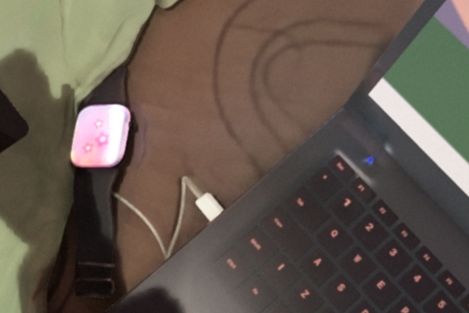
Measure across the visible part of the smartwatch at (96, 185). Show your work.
Real size: about 14.2 cm
Edges: (83, 296), (111, 75)
Size in the image = sqrt((111 - 83)^2 + (296 - 75)^2) = 223 px
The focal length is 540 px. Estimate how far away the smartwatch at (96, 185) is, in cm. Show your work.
Depth = focal length * real size / size in the image = 540 * 14.2 / 223 = 34.4 cm
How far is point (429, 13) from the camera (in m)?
0.242
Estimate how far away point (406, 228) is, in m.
0.306
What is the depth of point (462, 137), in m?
0.268
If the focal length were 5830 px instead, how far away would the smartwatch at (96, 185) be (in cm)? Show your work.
Depth = focal length * real size / size in the image = 5830 * 14.2 / 223 = 371.2 cm
